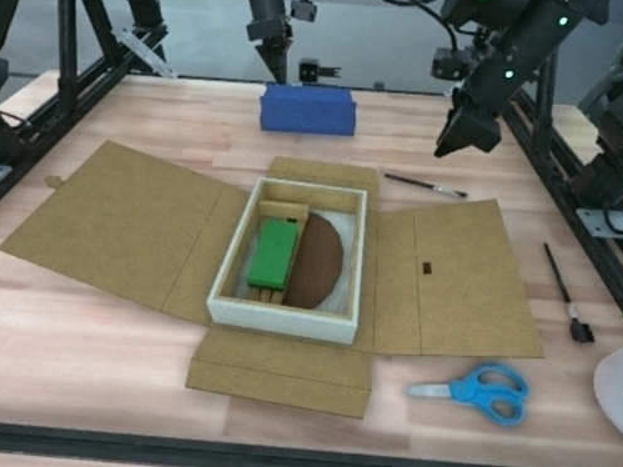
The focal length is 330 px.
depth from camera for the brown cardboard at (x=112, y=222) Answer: Approximately 15.5 in.
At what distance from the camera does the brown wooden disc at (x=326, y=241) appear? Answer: Approximately 17.5 in.
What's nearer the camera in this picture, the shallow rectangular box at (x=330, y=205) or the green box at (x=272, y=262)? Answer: The green box.
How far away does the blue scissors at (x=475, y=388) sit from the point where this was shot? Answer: Approximately 12.6 in.
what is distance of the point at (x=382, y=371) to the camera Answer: Approximately 13.4 in.
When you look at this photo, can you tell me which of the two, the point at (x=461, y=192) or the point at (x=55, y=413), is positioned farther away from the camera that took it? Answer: The point at (x=461, y=192).
